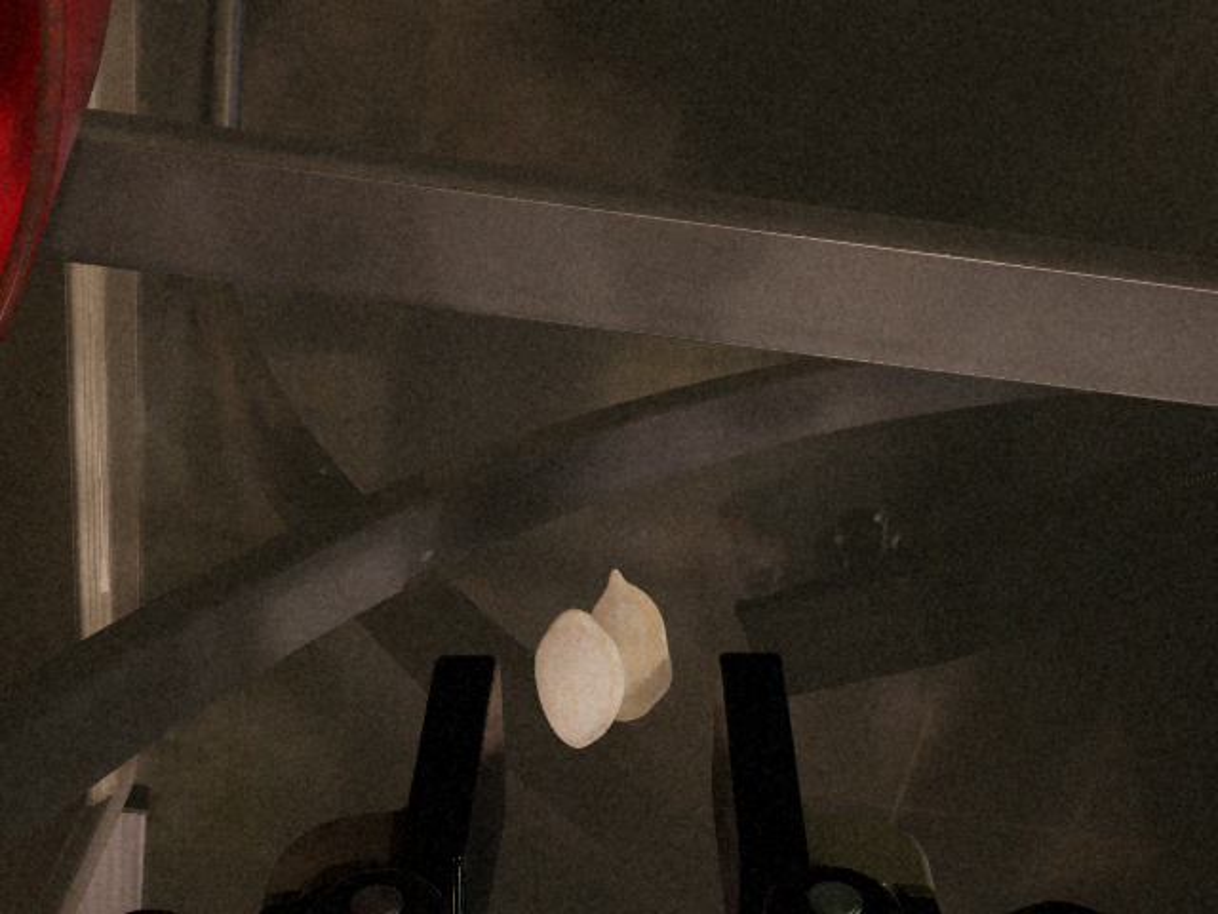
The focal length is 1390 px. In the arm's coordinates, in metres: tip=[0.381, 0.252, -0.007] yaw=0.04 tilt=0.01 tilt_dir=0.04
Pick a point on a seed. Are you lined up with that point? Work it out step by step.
Seed: pixel (632, 625)
Where the gripper would land: (607, 691)
Offset right in the image ~ 0.003 m
Offset up in the image ~ 0.008 m
Image right, in the arm's axes = (cos(yaw), sin(yaw)) = (cos(0.04), sin(0.04)) = (0.999, 0.040)
Image up, in the arm's axes = (-sin(yaw), cos(yaw)) = (-0.040, 0.999)
Move = offset right * image right + offset up * image up = 0.003 * (0.999, 0.040) + 0.008 * (-0.040, 0.999) = (0.003, 0.008) m
Target = tip + move = (0.381, 0.252) + (0.003, 0.008) = (0.384, 0.260) m
Length of the move = sqrt(0.003**2 + 0.008**2) = 0.009 m
Lined up (within 0.02 m)? 0.009 < 0.02, so yes
